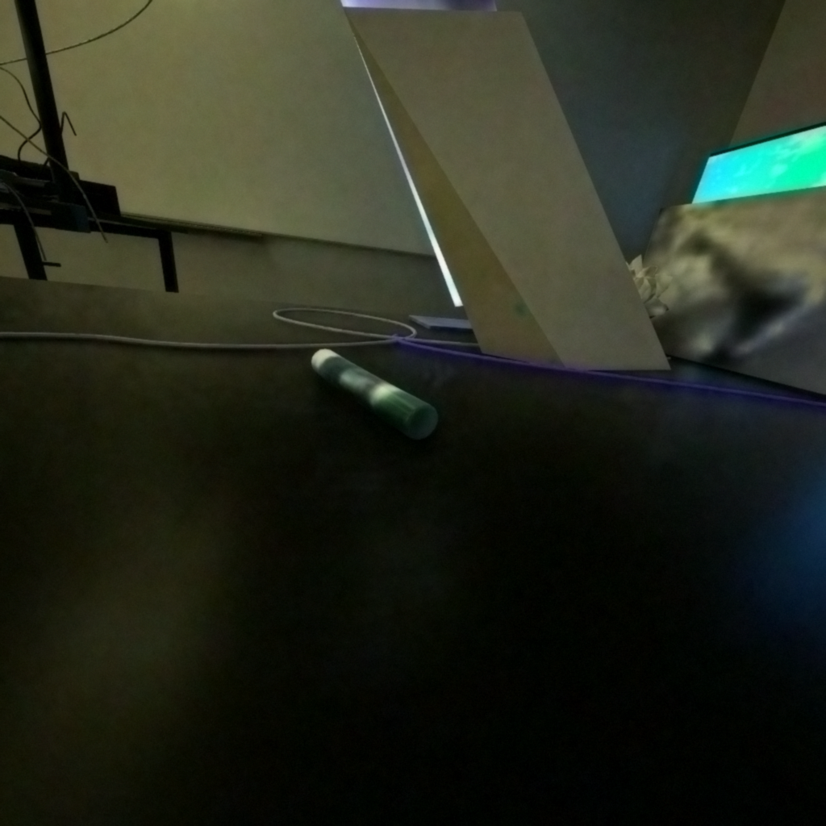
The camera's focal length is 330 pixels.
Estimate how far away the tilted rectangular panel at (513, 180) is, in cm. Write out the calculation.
Actual span ≈ 15.0 cm
Endpoints: (422, 219), (579, 153)
Apparent span = sqrt((579 - 422)^2 + (219 - 153)^2) = 170 px
Depth = focal length * actual span / apparent span = 330 * 15.0 / 170 = 29.1 cm
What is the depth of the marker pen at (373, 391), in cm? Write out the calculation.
Actual span ≈ 1.7 cm
Endpoints: (364, 406), (382, 379)
Apparent span = sqrt((382 - 364)^2 + (406 - 379)^2) = 32 px
Depth = focal length * actual span / apparent span = 330 * 1.7 / 32 = 17.5 cm
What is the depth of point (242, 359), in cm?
24.5
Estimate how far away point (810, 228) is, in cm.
35.7
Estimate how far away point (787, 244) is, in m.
0.373
